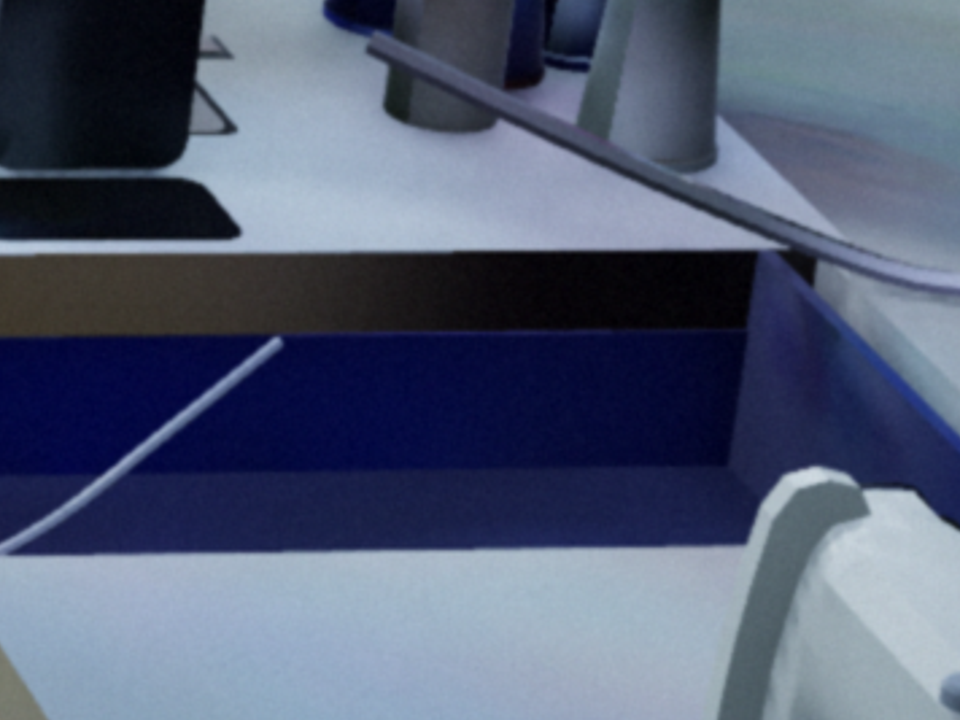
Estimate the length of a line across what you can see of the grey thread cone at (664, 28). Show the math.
Real span ≈ 5.7 cm
Edge pixels: (604, 13), (719, 43)
Span in pixels = √((719 − 604)² + (43 − 13)²) = 119 px
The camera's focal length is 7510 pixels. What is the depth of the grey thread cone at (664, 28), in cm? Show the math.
Distance from the camera = focal length × real span ÷ span in pixels = 7510 × 5.7 ÷ 119 = 359.7 cm
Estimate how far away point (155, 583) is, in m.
3.044
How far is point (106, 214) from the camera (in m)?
3.437
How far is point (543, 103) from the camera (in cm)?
364.5
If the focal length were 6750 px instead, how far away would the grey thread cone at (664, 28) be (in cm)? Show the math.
Distance from the camera = focal length × real span ÷ span in pixels = 6750 × 5.7 ÷ 119 = 323.3 cm
